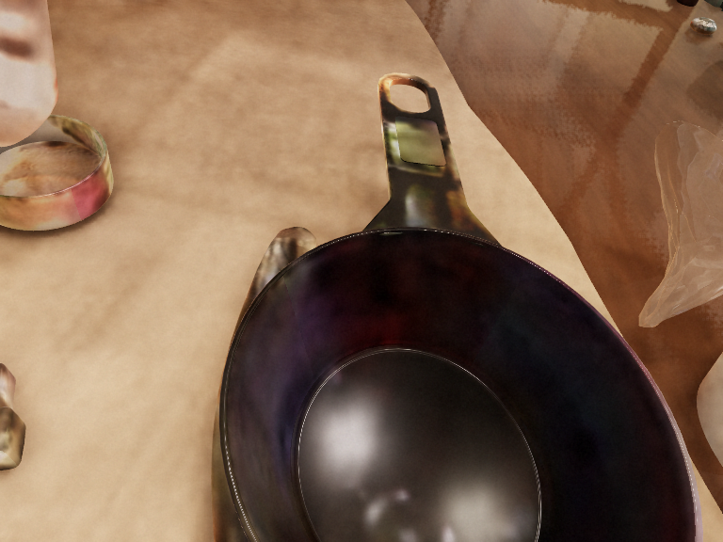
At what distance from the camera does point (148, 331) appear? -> Looks like 13.9 cm.
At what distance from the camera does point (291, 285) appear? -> Looks like 11.4 cm.
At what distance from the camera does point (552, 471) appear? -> Looks like 12.0 cm.
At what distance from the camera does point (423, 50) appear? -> Looks like 27.6 cm.
